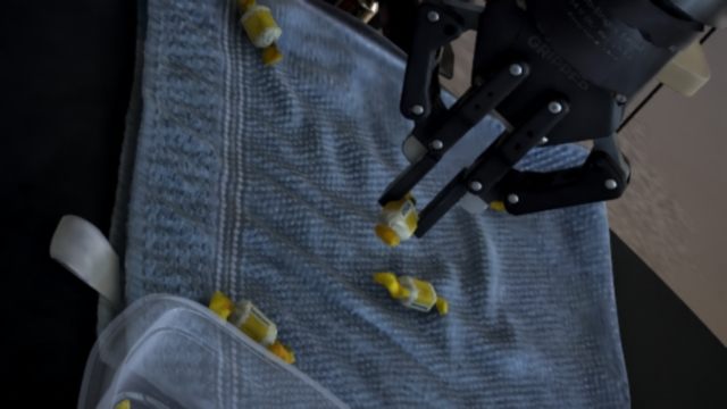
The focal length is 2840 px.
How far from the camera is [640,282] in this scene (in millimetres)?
1716

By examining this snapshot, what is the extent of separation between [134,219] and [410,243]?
0.217 metres

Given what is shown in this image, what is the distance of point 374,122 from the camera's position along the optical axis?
1611 mm

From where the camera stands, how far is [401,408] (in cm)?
141.7

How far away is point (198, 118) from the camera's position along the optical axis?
1.477m

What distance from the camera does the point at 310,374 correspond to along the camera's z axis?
4.547 feet

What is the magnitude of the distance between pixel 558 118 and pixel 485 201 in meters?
0.060

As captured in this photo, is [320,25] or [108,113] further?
[320,25]

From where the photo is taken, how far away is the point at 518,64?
4.316 ft

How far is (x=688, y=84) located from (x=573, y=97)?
0.655m

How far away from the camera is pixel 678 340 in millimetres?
1697

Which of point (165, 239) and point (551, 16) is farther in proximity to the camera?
point (165, 239)

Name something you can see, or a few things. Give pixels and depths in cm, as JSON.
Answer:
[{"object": "sweet", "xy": [401, 217], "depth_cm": 135.0}, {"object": "yellow wrapped candy", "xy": [265, 30], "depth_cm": 156.8}]

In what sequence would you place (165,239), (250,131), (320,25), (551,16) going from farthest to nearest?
(320,25), (250,131), (165,239), (551,16)

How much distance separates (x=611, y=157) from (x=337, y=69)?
12.61 inches

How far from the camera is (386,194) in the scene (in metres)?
1.362

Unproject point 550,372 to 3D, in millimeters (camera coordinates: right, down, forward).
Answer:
(102, 91, 1549)

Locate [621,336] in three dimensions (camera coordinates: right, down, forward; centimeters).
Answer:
(15.0, 7.7, 165.1)
